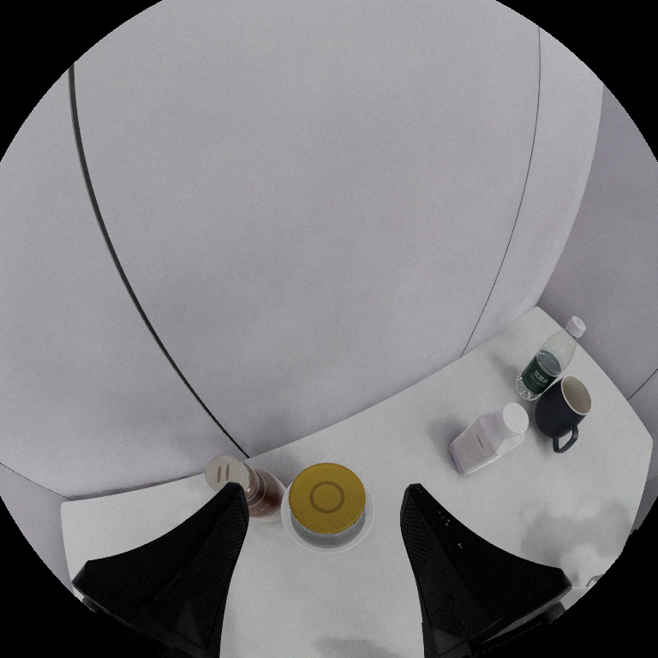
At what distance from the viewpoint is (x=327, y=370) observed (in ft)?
0.838

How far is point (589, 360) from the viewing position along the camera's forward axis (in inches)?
16.07

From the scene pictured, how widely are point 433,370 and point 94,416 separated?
18.58 inches

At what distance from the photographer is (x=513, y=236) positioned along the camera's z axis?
269 millimetres

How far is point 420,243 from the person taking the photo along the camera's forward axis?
201mm

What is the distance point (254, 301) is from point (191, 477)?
295 mm

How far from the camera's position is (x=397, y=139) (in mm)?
129

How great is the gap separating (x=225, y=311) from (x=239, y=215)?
6.3 cm

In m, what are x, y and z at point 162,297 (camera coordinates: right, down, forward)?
(-0.098, -0.018, 0.127)

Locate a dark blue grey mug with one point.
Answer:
(559, 411)

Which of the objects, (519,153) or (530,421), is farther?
(530,421)

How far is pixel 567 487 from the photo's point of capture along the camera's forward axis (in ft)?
0.743

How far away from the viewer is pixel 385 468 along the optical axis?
0.302 m

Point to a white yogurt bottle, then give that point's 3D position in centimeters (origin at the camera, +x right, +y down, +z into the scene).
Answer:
(483, 439), at (18.0, 12.8, 23.8)

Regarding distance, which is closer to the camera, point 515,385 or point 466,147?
point 466,147

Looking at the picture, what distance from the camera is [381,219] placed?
167 mm

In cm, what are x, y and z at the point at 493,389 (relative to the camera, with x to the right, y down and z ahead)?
(29.4, 10.8, 38.1)

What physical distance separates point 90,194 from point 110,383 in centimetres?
13.9

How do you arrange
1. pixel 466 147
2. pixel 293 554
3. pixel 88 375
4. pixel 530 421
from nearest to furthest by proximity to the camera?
pixel 88 375, pixel 466 147, pixel 293 554, pixel 530 421

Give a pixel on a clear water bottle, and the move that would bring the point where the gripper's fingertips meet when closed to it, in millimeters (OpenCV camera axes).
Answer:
(539, 381), offset (356, 20, 234)
